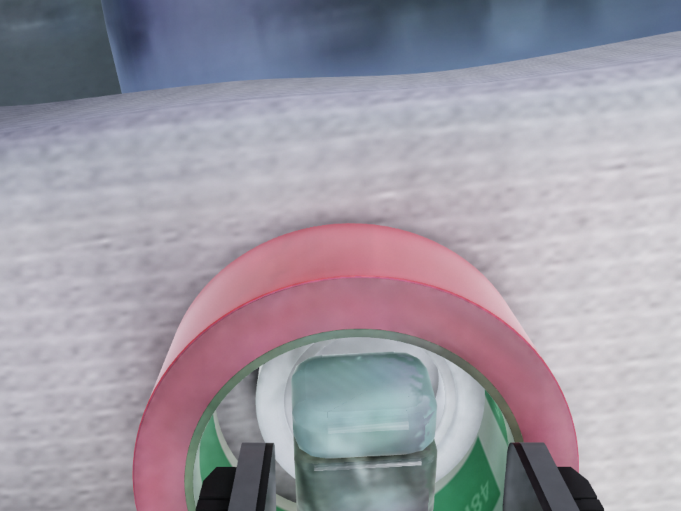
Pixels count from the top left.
Along the viewing direction, how far away is the surface at [64, 303], in cm?
It's about 21.6 centimetres away.
In the gripper frame, how far must I translate up or down so I'm aligned with the surface at [64, 303], in cm?
Target offset 2.0 centimetres up.
Which way is the surface at [64, 303] from the fingertips, left or right, and how far, in cm?
Around 8.4 centimetres to the left.
Where's the surface at [656, 101] relative to the claw, left or right?
Right, as far as I can tell.
Shift the hand to face the surface at [499, 301]: how much over and up or down, in cm?
I'd say 2.8 centimetres to the right and 2.9 centimetres up.
How far ahead of your fingertips is the surface at [499, 301], counting only the way the gripper faces, in cm?
The surface at [499, 301]: 3.6 centimetres.
The surface at [656, 101]: how far in front of the fingers, along the direction the hand points, in cm?
Approximately 5.8 centimetres.
